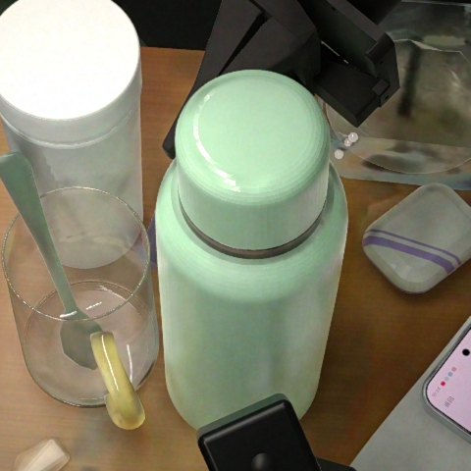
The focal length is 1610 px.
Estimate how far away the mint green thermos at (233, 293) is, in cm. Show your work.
True span ~ 7.9 cm
Opposite edges: (160, 293), (336, 295)
Apparent span = sqrt((336 - 160)**2 + (295 - 293)**2) = 176 px
Depth = focal length * true span / apparent span = 1610 * 7.9 / 176 = 72.3 cm
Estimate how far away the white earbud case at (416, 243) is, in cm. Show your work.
True span ~ 6.1 cm
Opposite edges: (380, 272), (467, 204)
Apparent span = sqrt((467 - 380)**2 + (272 - 204)**2) = 110 px
Depth = focal length * true span / apparent span = 1610 * 6.1 / 110 = 89.3 cm
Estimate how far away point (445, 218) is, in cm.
86.7
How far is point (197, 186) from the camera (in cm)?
62.8
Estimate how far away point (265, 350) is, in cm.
72.2
